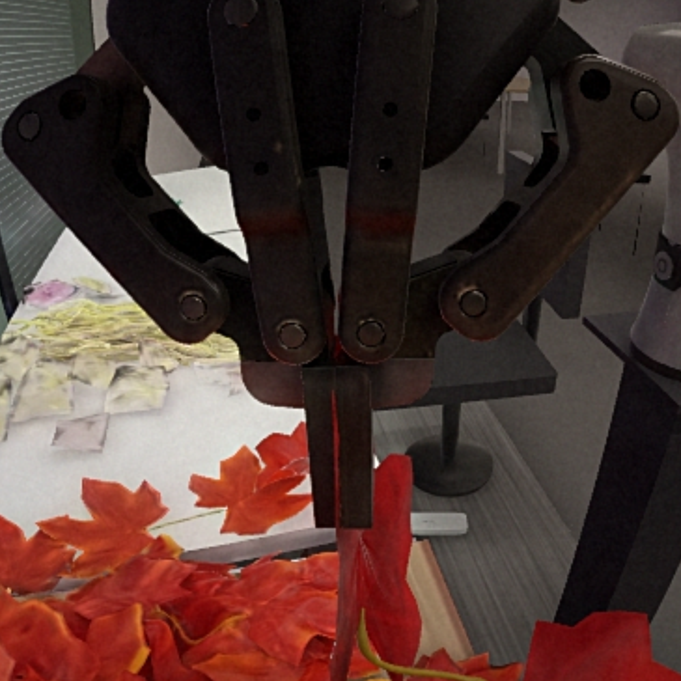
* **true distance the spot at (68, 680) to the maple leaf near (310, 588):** 0.180 m
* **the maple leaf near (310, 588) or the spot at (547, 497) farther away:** the spot at (547, 497)
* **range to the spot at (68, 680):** 0.298 m
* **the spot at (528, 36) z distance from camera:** 0.091 m
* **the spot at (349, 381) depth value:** 0.111 m
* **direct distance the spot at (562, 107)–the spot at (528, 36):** 0.014 m
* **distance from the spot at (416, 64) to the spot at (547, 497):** 1.595 m
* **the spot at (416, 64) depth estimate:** 0.088 m
